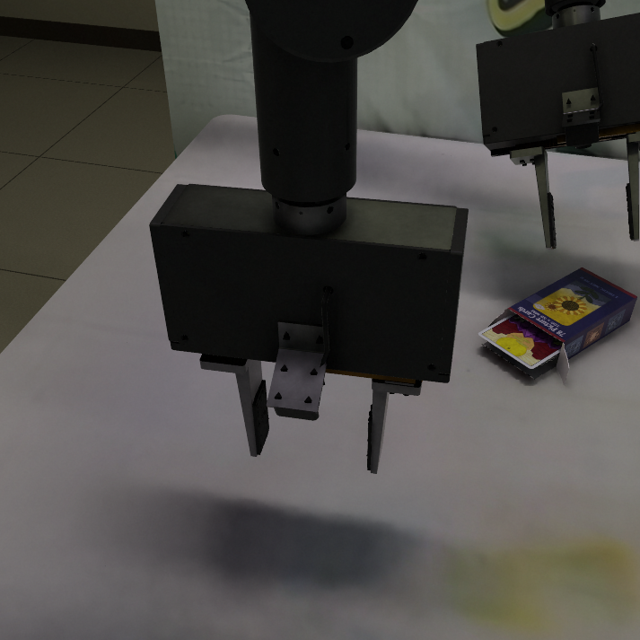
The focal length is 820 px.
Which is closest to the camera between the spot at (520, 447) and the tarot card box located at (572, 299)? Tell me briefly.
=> The spot at (520, 447) is the nearer one.
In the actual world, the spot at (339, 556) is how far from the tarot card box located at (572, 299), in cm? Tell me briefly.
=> It's about 32.1 centimetres.
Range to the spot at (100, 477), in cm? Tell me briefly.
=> 58.6 centimetres, roughly.
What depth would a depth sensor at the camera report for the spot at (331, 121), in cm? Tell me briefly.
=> The camera is 36.3 centimetres from the spot at (331, 121).
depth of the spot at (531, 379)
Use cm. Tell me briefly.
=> 67.1 centimetres, roughly.
